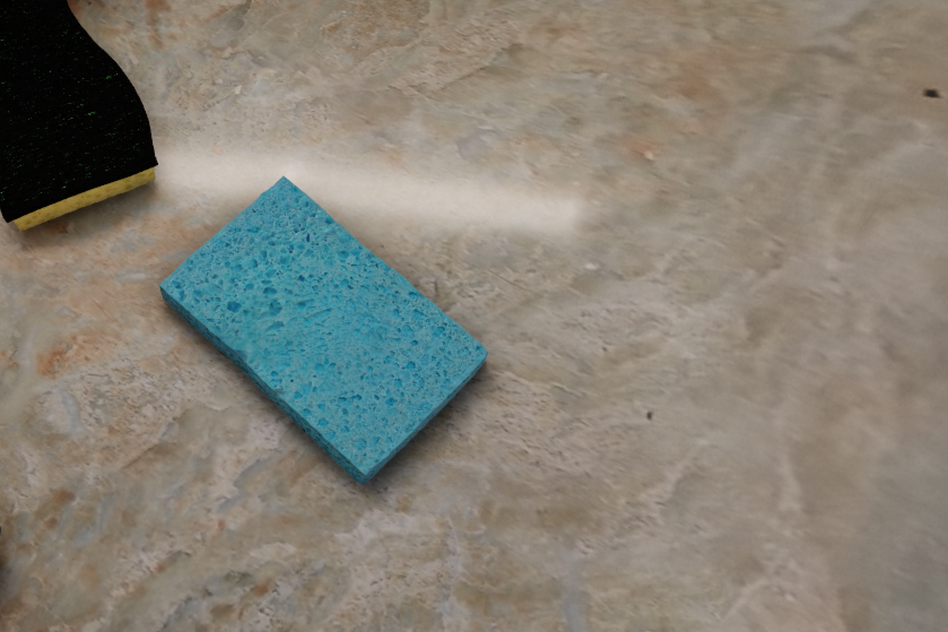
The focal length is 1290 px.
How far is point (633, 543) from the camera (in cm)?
52.0
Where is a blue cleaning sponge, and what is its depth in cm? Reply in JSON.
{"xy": [305, 276], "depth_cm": 54.5}
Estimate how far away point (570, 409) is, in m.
0.542
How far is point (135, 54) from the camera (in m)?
0.602
